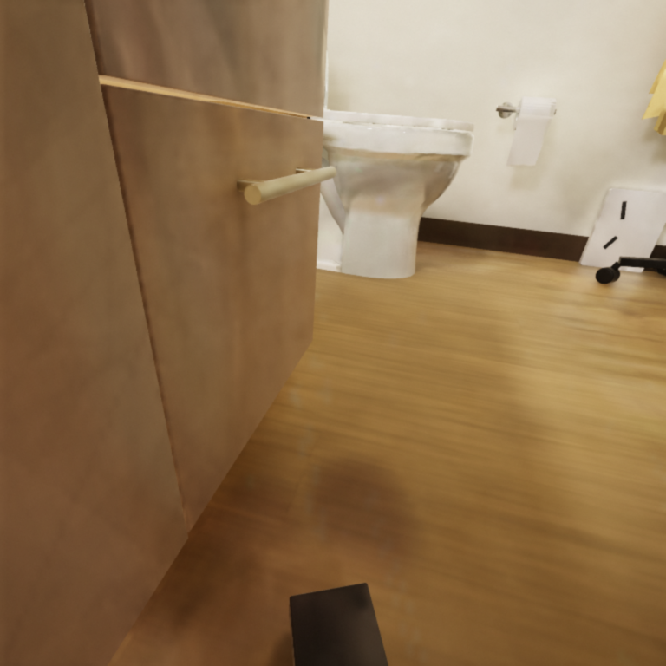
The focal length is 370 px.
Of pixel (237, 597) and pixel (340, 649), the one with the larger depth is pixel (237, 597).
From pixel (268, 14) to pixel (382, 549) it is 48.0 centimeters.
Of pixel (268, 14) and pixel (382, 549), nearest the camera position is pixel (268, 14).
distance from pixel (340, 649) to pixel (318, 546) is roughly 12.3 centimeters
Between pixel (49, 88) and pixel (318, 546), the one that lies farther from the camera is pixel (318, 546).
